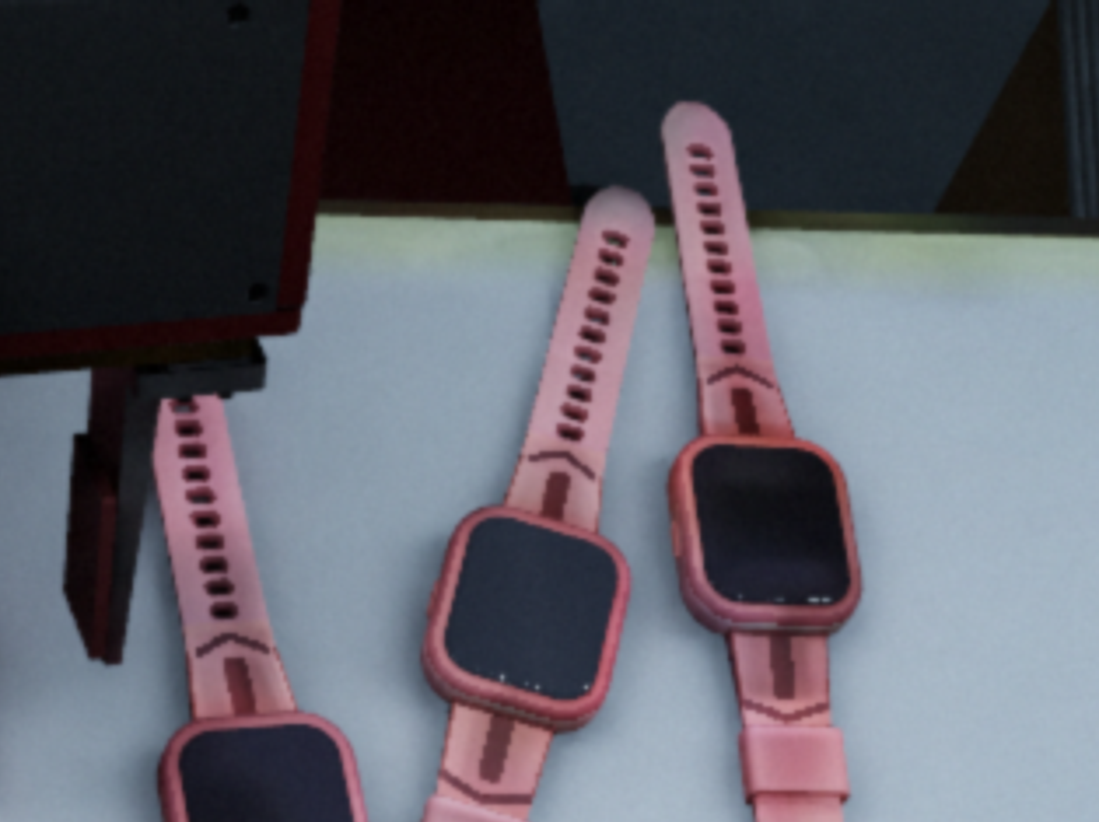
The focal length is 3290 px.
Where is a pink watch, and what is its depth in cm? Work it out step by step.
Pixel: (509, 694)
Opposite edges: (434, 585), (622, 626)
Size in pixels = sqrt((622 - 434)**2 + (626 - 585)**2) = 192 px
Physical size ~ 4.5 cm
Distance = focal length * physical size / size in pixels = 3290 * 4.5 / 192 = 77.1 cm
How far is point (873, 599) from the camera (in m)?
0.80
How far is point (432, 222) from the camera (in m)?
0.82
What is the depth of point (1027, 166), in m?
1.44
